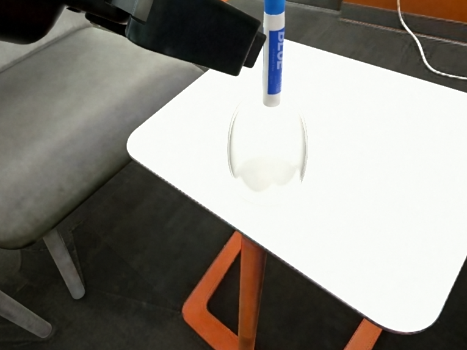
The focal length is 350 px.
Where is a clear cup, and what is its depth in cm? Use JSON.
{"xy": [257, 132], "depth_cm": 32.8}
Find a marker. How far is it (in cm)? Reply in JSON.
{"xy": [268, 82], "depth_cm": 31.4}
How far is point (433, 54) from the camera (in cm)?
156.6
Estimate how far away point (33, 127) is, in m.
0.828
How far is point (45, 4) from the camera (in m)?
0.130
